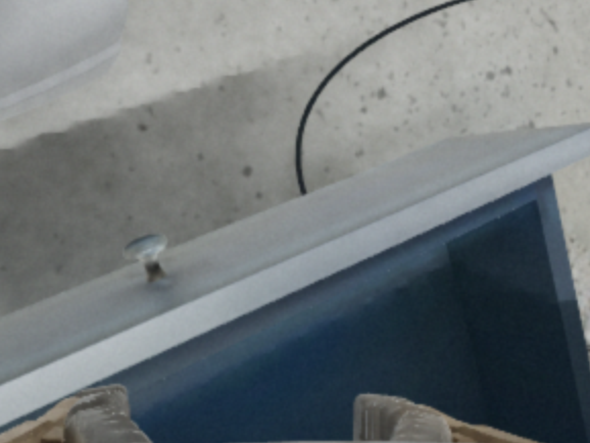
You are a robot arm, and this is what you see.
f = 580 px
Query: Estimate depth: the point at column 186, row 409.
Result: about 16.0 inches
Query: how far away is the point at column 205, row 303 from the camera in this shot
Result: about 11.5 inches
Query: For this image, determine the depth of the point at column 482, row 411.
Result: about 21.4 inches
